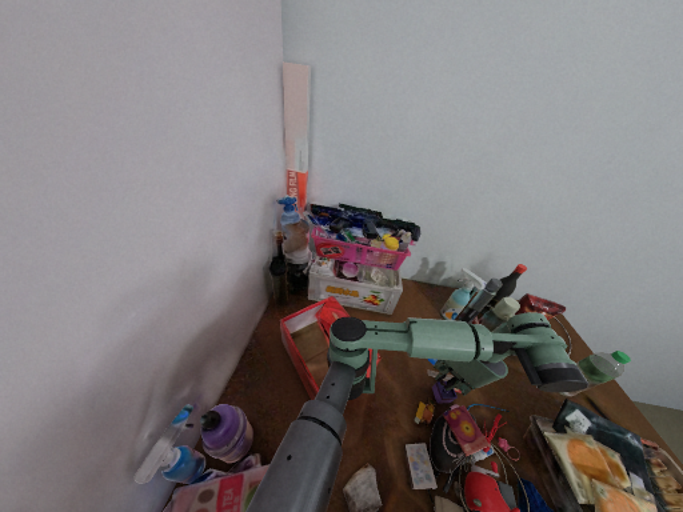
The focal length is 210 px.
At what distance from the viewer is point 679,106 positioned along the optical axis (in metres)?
0.554

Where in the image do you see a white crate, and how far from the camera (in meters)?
(344, 294), 0.824 meters

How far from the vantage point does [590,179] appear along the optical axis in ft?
2.243

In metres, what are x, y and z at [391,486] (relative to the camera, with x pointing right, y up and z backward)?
(0.115, -0.531, -0.489)

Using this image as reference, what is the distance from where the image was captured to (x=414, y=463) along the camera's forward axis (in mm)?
511

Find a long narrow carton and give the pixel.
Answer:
(298, 102)

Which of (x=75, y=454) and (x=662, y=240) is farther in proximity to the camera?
(x=662, y=240)

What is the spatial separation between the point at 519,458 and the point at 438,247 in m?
0.670

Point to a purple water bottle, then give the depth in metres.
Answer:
(227, 442), 0.410 metres

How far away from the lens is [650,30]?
48.4 cm

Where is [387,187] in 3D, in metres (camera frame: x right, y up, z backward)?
(0.170, 0.254, -0.785)

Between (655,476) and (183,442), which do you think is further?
(655,476)

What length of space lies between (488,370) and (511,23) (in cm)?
79.9

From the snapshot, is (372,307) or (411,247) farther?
(411,247)

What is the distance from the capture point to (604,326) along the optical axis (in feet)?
3.532

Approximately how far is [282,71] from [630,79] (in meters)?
0.906

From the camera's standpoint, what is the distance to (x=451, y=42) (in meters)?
0.536

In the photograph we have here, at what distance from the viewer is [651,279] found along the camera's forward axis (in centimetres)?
87.8

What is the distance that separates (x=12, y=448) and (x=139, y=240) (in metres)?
0.221

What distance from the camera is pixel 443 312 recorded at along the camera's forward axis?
859 millimetres
